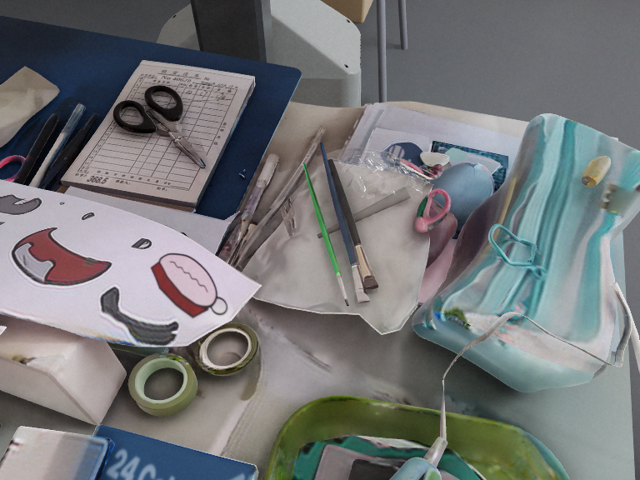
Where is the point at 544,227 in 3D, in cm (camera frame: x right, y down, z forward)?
(14.1, -0.8, 34.6)

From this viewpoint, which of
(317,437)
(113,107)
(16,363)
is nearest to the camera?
(16,363)

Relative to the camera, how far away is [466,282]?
32.6 cm

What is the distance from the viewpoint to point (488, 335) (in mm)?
300

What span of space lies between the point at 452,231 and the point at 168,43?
1040 millimetres

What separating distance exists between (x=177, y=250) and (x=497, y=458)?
0.242 metres

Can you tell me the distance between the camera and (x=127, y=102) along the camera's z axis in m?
0.530

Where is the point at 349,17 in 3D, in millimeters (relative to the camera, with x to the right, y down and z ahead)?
(106, -798, 1984)

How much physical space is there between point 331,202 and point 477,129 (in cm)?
18.7

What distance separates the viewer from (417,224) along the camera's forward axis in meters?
0.386

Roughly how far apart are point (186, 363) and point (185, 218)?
133 millimetres

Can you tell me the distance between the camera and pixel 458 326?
31.3 cm

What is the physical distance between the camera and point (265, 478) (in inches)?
12.62

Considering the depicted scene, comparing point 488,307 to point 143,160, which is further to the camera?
point 143,160

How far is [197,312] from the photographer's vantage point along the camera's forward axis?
34.1 cm

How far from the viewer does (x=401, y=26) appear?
5.960 ft

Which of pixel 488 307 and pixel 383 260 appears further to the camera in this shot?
pixel 383 260
